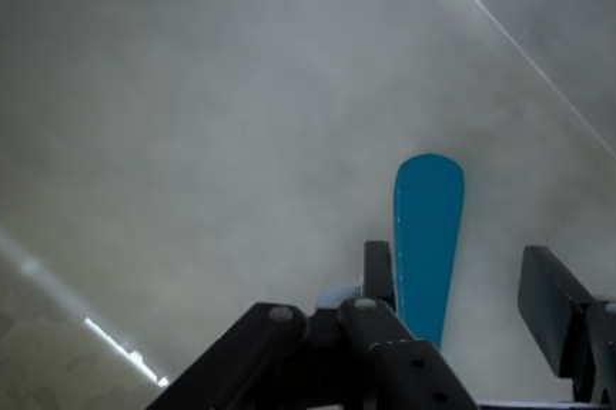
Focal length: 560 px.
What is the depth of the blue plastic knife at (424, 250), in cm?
18.7
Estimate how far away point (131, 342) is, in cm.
19.9
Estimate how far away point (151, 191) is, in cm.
19.1
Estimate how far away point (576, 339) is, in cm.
13.4
